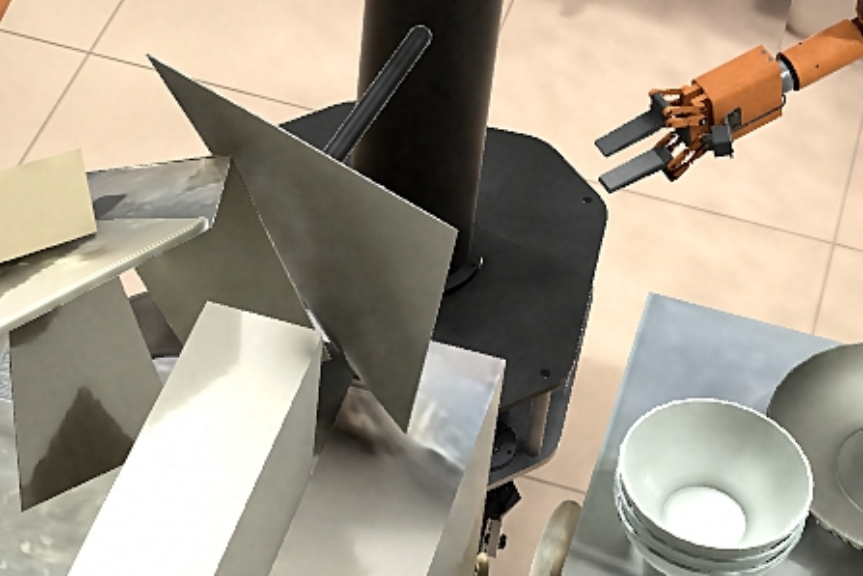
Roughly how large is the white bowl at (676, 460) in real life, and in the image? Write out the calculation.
True span: about 16.8 cm
Opposite edges: (627, 434), (801, 521)
Apparent span = sqrt((801 - 627)^2 + (521 - 434)^2) = 195 px
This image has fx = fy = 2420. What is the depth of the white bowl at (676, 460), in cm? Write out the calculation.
Depth = focal length * true span / apparent span = 2420 * 16.8 / 195 = 208.5 cm
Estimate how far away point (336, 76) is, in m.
3.841
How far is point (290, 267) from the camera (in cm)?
224.3
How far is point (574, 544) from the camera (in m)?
2.172
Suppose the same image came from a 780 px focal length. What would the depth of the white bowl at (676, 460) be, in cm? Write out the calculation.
Depth = focal length * true span / apparent span = 780 * 16.8 / 195 = 67.2 cm
